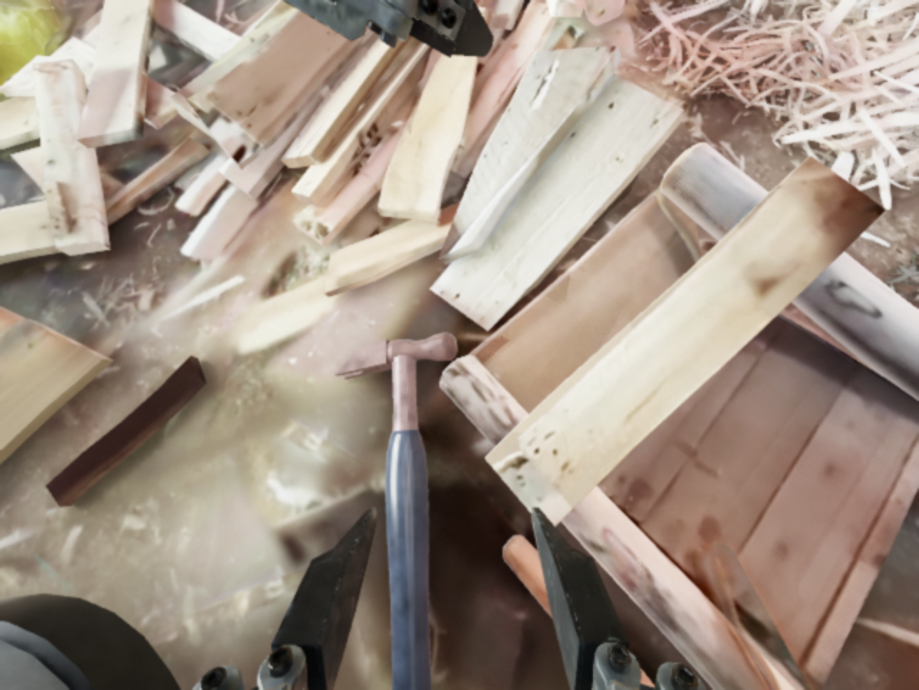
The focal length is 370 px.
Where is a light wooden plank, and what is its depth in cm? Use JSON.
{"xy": [655, 384], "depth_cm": 23.8}
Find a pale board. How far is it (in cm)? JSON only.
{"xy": [547, 212], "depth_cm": 32.4}
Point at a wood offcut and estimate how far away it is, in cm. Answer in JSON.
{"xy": [69, 486], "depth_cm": 33.0}
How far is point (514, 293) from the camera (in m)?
0.326
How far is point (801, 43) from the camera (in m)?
0.411
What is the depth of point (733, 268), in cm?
24.7
